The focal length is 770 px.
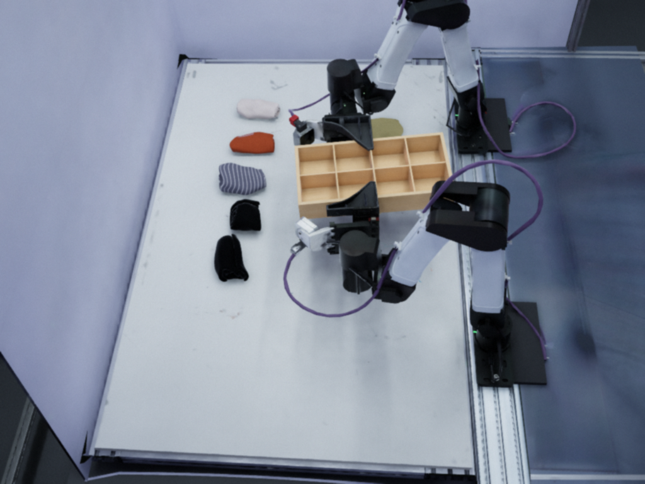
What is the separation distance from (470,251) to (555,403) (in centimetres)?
37.5

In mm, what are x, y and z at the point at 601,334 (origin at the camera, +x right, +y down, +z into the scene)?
(549, 182, 1520)

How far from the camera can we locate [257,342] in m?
1.54

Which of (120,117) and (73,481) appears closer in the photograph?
(73,481)

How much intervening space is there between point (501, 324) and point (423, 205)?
0.940 ft

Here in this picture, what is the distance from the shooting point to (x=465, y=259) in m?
1.65

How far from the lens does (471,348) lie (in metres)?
1.51

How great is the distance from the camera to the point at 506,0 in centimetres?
194.8

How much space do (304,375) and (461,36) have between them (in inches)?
30.51

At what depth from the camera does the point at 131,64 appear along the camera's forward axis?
1689 mm

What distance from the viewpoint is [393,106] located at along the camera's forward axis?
1940 mm

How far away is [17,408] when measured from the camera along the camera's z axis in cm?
248.1

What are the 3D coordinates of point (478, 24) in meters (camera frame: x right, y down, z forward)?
(0.405, -0.565, 2.006)

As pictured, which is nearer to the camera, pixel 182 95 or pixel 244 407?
pixel 244 407

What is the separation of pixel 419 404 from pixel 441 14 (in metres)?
0.77

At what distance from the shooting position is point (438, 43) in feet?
6.70

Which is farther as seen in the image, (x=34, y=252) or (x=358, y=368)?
(x=358, y=368)
